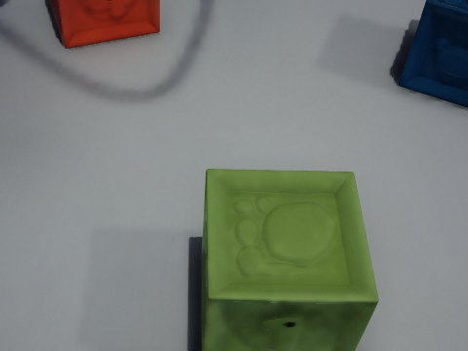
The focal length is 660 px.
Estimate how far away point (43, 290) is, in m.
0.263
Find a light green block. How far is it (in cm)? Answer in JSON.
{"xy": [267, 298], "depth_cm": 20.3}
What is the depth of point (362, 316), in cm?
21.2
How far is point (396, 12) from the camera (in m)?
0.396
